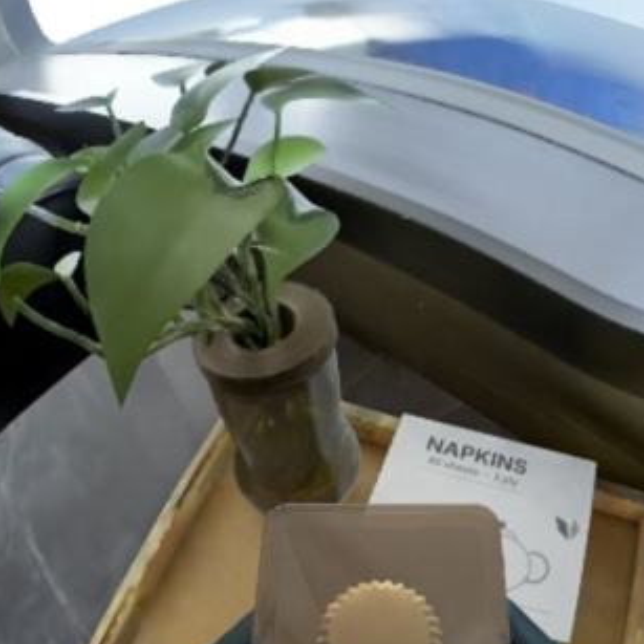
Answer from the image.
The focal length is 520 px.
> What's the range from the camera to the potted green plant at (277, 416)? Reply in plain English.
0.221 m or so.
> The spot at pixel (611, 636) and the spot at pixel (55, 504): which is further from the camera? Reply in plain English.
The spot at pixel (55, 504) sits farther back.
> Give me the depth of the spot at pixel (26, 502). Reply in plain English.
Close to 0.318 m.
